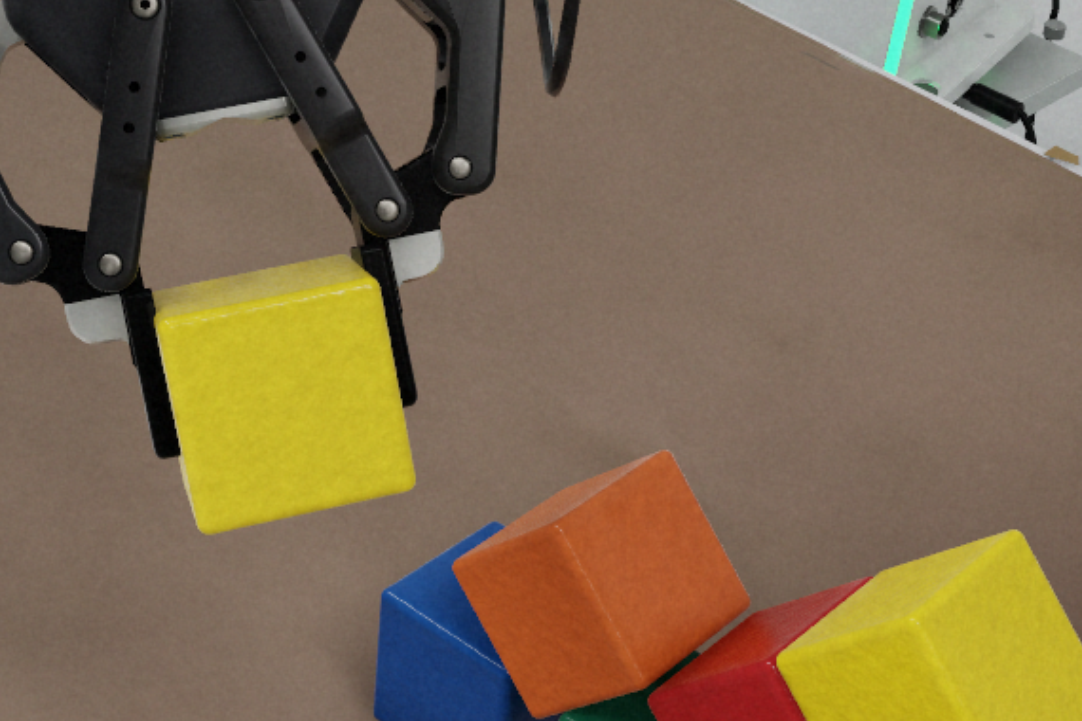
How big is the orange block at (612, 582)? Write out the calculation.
True span: about 6.6 cm
Edges: (495, 647), (712, 529)
Span in pixels = sqrt((712 - 495)^2 + (647 - 529)^2) = 247 px
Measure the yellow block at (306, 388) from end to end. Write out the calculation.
True span: about 4.9 cm
Edges: (172, 414), (396, 371)
Span in pixels = sqrt((396 - 172)^2 + (414 - 371)^2) = 228 px
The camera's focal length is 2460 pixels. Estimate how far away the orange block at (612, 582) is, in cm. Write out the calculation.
Depth = focal length * true span / span in pixels = 2460 * 6.6 / 247 = 65.7 cm
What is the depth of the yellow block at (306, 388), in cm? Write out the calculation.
Depth = focal length * true span / span in pixels = 2460 * 4.9 / 228 = 52.9 cm
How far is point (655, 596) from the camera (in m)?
0.64
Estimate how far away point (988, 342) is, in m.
0.91
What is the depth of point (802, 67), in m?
1.08
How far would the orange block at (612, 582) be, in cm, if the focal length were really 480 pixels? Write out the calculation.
Depth = focal length * true span / span in pixels = 480 * 6.6 / 247 = 12.8 cm
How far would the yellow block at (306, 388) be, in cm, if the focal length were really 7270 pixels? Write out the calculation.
Depth = focal length * true span / span in pixels = 7270 * 4.9 / 228 = 156.2 cm
